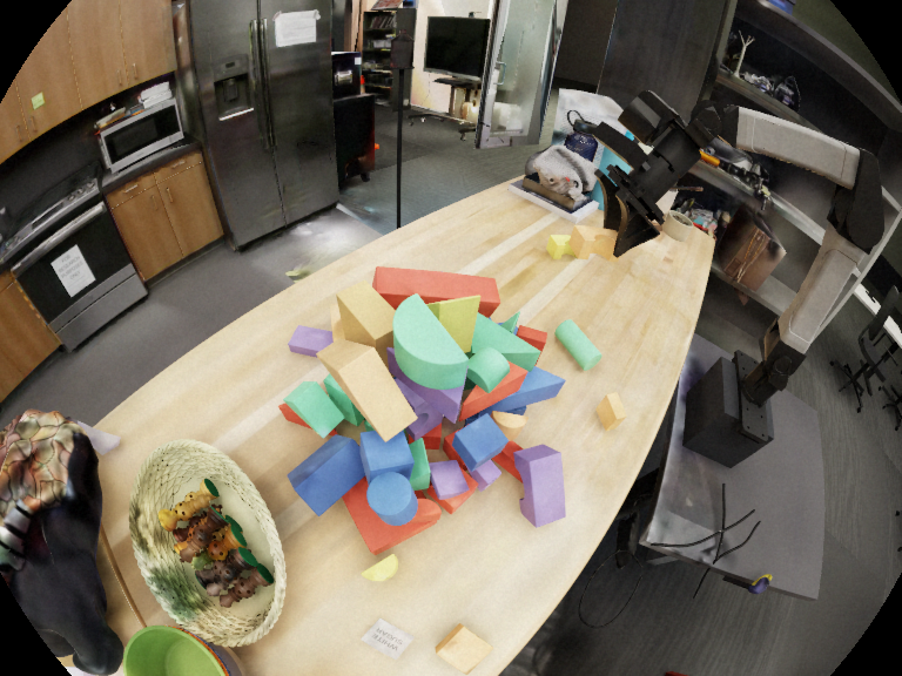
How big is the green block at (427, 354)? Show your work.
Real span ≈ 7.6 cm
Edge pixels: (394, 313), (454, 388)
Span in pixels = √((454 - 394)² + (388 - 313)²) = 96 px
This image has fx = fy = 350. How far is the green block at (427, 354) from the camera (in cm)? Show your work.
Depth = focal length × real span / span in pixels = 350 × 7.6 / 96 = 27.7 cm
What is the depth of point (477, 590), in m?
0.291
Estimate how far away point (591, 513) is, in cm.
35.2
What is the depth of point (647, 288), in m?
0.642
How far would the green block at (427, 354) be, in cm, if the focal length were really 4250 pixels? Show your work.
Depth = focal length × real span / span in pixels = 4250 × 7.6 / 96 = 336.5 cm
